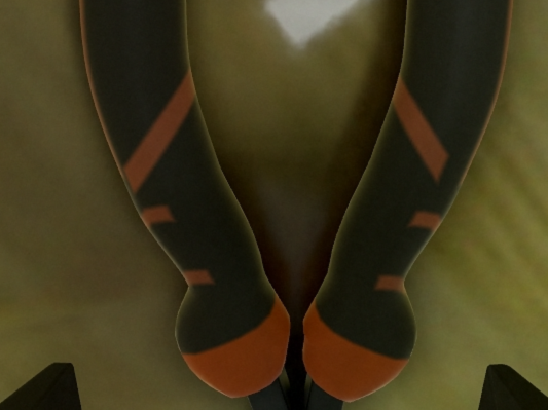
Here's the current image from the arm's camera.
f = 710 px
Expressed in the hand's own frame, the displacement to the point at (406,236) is 20 millimetres to the right, 19 millimetres up and 15 millimetres forward.
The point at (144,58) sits 98 millimetres from the camera.
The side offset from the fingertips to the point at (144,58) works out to 18 millimetres to the left.
